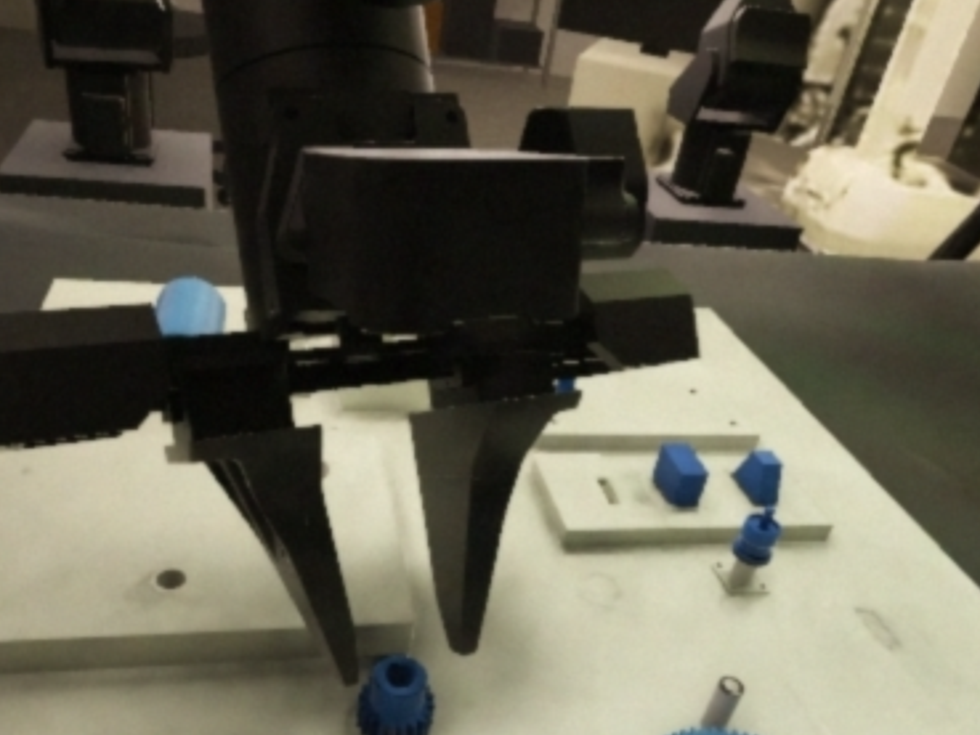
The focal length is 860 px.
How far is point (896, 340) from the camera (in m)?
0.56
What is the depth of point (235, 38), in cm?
20.4
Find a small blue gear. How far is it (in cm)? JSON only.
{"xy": [399, 712], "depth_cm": 23.6}
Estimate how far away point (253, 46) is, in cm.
20.2
